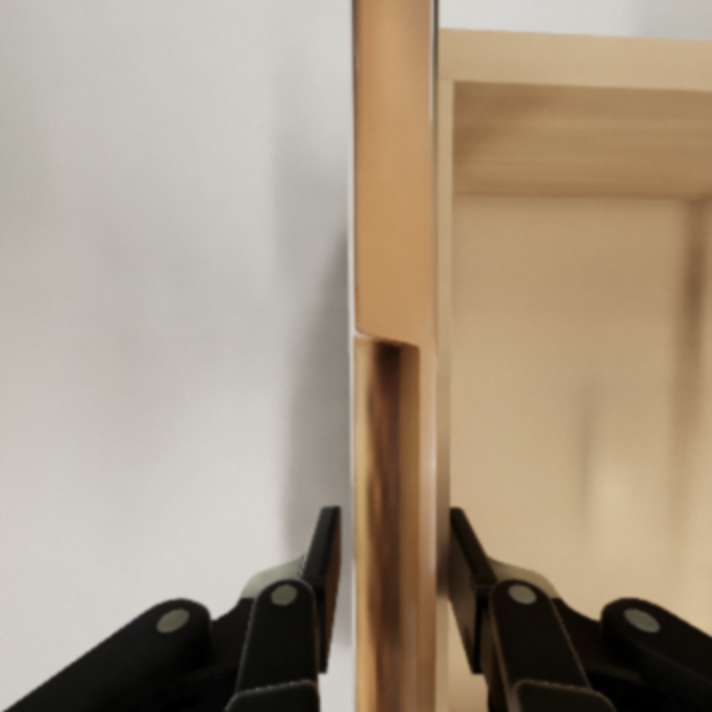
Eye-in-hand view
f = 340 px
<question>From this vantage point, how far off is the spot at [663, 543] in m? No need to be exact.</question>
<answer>approximately 0.16 meters</answer>
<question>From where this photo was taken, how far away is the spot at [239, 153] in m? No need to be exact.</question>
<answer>approximately 0.22 meters</answer>
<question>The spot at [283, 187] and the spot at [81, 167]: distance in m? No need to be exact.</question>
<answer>approximately 0.12 meters</answer>
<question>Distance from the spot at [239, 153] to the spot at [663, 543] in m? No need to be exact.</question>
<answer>approximately 0.32 meters</answer>
